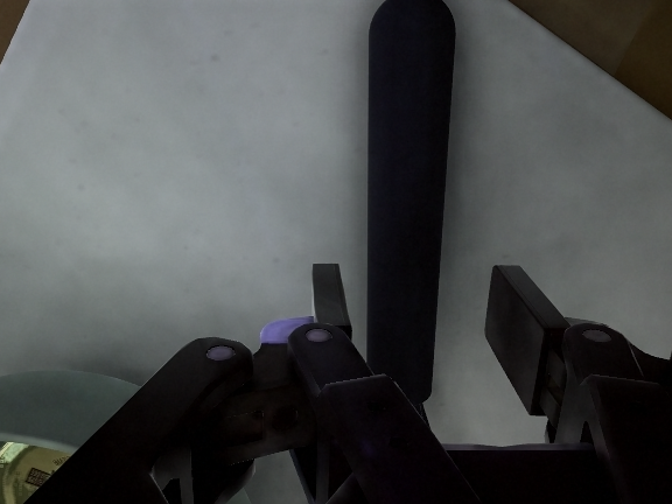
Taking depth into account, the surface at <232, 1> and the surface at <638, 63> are 15.0 centimeters apart.
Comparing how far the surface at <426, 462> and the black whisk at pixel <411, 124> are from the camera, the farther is the black whisk at pixel <411, 124>.
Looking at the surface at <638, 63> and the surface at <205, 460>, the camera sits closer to the surface at <205, 460>.
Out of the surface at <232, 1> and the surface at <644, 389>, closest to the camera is the surface at <644, 389>.
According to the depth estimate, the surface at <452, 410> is 23.8 centimeters from the camera.
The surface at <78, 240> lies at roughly 20.7 centimeters from the camera.
